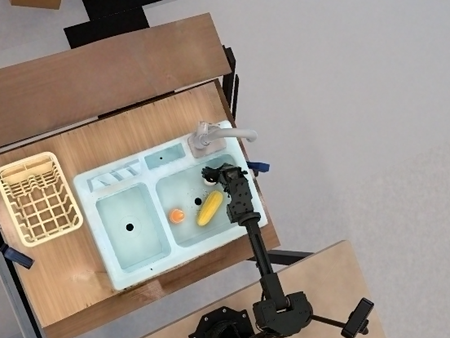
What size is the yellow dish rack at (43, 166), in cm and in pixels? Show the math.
Physical size ≈ 18.4 cm
Edges: (23, 159), (55, 237)
Size in the image = √((55 - 23)² + (237 - 159)²) = 84 px
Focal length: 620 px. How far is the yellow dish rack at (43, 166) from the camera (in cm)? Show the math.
Depth = focal length · physical size / size in the image = 620 · 18.4 / 84 = 135.8 cm
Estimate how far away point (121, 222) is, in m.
1.391
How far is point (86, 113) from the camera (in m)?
1.334
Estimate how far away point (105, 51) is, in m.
1.359
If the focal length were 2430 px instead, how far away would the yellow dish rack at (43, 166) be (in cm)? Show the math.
Depth = focal length · physical size / size in the image = 2430 · 18.4 / 84 = 532.3 cm
